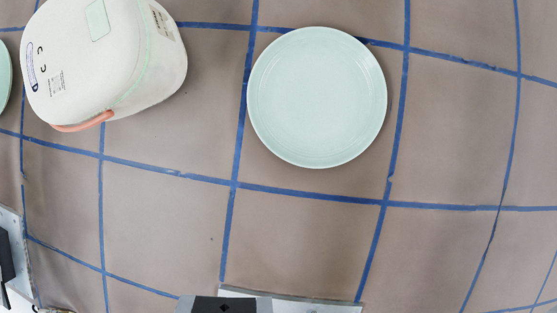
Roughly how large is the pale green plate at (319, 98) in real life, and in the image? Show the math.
Real span ≈ 20.0 cm
Opposite edges: (316, 26), (316, 168)
Span in the image = 168 - 26 = 142 px
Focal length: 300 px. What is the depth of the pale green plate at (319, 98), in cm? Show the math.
Depth = focal length * real span / span in the image = 300 * 20.0 / 142 = 42.3 cm
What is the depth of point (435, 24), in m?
0.393
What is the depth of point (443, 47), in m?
0.393
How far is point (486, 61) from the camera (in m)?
0.380
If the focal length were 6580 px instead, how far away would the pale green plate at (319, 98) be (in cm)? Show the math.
Depth = focal length * real span / span in the image = 6580 * 20.0 / 142 = 926.8 cm
